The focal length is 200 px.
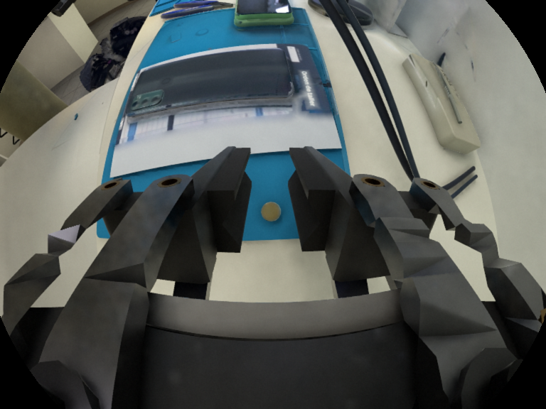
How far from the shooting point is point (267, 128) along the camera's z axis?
0.522ft

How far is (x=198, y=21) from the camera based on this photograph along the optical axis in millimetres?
202

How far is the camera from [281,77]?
16.3cm

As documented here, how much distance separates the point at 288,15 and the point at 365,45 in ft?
0.645

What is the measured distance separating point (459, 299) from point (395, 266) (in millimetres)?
10

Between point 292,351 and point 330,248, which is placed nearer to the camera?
point 292,351

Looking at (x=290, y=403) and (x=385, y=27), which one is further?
(x=385, y=27)

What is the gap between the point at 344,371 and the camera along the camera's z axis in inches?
0.55

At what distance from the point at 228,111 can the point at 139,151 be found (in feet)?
0.292

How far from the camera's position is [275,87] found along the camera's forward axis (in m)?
0.160

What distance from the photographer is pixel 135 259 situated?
2.0 centimetres

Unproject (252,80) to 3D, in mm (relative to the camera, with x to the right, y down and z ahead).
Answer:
(-19, -113, 161)

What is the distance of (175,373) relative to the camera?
0.013 meters

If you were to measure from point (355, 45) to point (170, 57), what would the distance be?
220 millimetres

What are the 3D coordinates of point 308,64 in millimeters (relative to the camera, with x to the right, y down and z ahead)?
(38, -148, 178)

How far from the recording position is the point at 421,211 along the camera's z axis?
1.67 inches

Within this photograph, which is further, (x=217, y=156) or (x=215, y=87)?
(x=215, y=87)

